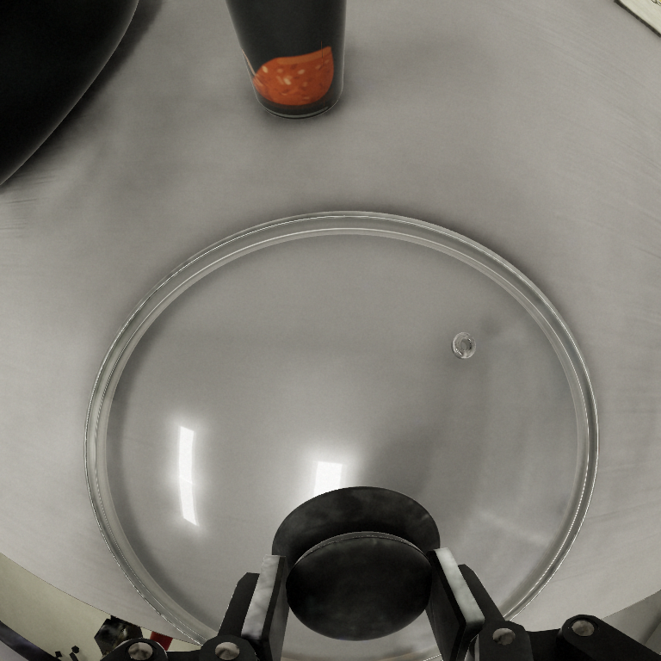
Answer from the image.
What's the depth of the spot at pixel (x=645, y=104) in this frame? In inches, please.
approx. 5.2 in
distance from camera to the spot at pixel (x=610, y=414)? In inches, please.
approx. 5.3 in
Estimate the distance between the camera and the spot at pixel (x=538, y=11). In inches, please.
approx. 5.2 in
